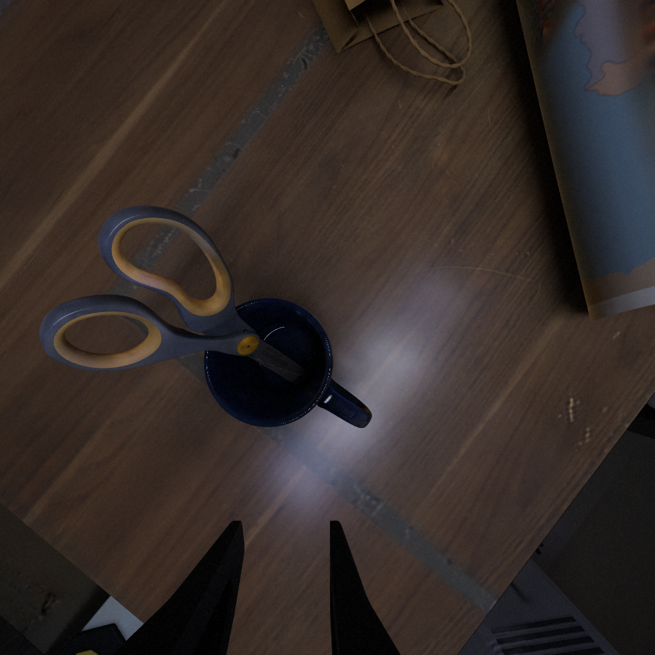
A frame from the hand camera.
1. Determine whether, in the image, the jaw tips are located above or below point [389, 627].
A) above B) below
A
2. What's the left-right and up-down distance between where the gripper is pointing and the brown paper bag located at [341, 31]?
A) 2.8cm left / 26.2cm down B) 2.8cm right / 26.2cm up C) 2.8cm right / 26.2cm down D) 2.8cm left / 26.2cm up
B
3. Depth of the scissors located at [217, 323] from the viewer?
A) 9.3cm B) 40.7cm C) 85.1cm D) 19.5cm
D
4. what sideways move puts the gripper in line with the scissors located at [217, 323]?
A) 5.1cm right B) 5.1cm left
B
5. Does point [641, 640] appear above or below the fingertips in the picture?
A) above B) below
B
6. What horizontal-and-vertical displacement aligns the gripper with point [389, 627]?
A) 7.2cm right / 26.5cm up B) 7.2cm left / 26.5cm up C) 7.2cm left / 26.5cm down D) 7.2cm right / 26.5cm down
D
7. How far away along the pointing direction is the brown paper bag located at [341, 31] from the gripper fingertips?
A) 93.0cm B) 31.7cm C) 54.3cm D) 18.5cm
B
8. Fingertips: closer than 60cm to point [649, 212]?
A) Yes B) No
A
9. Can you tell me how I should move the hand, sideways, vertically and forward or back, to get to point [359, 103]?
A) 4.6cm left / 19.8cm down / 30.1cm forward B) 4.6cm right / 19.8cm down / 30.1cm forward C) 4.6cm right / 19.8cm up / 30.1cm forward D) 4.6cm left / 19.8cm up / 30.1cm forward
C
